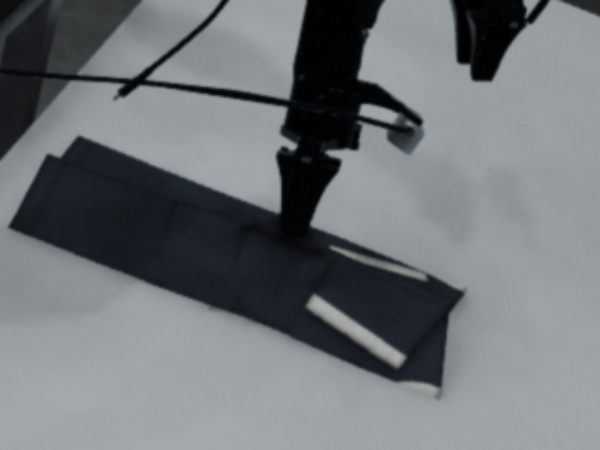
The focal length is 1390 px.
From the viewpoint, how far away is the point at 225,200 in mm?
1335

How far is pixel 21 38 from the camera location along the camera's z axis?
4.843 ft

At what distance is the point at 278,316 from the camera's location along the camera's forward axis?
1213 mm

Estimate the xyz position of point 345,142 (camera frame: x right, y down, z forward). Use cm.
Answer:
(3.9, -7.1, 119.4)

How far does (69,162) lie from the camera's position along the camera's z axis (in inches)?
49.21

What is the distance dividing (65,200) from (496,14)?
0.434 metres

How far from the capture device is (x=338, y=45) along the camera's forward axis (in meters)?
1.180

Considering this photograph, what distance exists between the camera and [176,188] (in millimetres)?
1326

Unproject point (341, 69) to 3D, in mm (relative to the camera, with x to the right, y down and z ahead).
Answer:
(36, -133, 1186)

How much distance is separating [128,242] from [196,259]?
6.2 centimetres

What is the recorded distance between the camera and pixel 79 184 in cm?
124.1

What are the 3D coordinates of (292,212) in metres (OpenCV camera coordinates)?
(-0.007, -0.011, 1.216)

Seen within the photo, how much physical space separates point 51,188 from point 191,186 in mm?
154

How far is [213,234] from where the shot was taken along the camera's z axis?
123.0 centimetres

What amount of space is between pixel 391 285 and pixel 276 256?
0.341 ft

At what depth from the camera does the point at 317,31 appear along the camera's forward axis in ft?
3.876
